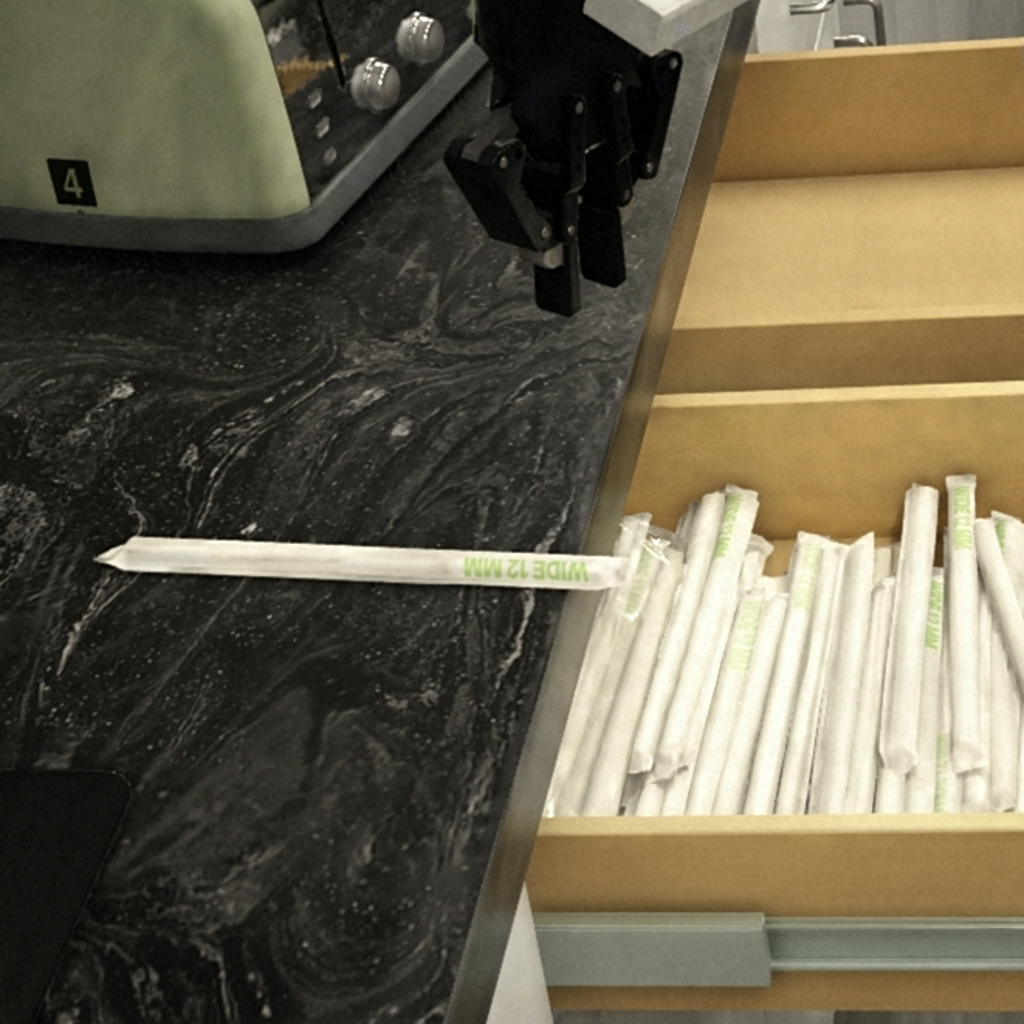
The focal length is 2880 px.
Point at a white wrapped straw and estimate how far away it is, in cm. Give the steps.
Position in the image: (482, 563)
Edges: (104, 553), (625, 574)
Apparent size = √((625 - 104)² + (574 - 553)²) = 521 px
True size ≈ 23.9 cm
Depth = focal length × true size / apparent size = 2880 × 23.9 / 521 = 132.1 cm
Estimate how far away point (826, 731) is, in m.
1.318
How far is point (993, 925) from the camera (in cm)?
118.0
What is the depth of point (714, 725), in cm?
132.7
